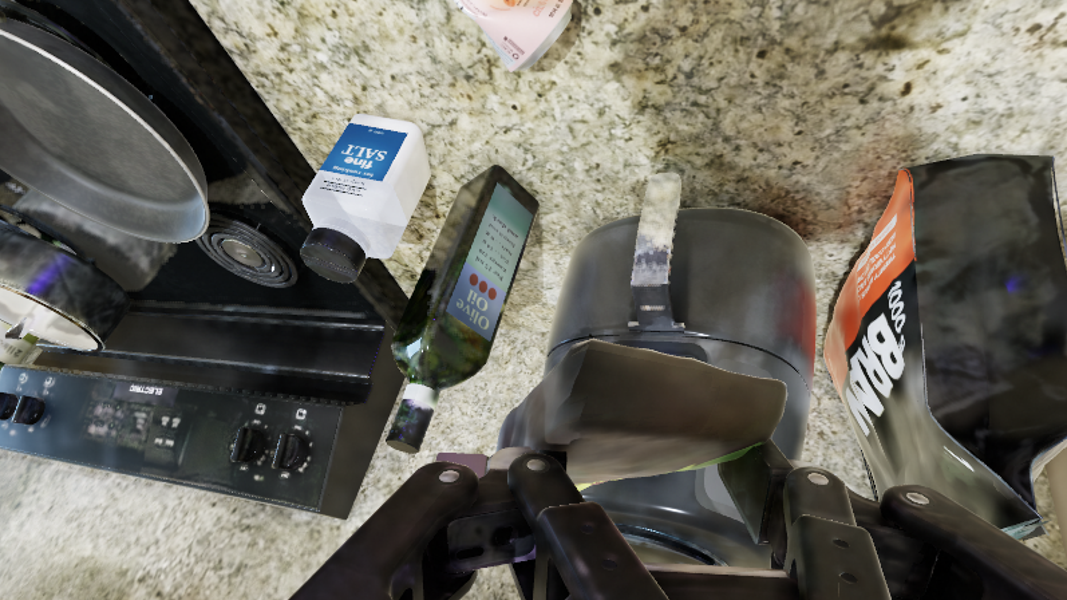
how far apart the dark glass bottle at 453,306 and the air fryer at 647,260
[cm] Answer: Around 18cm.
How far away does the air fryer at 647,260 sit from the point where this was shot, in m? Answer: Around 0.45m.
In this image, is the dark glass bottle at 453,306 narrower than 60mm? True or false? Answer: False.
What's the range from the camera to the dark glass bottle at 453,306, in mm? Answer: Around 496mm.
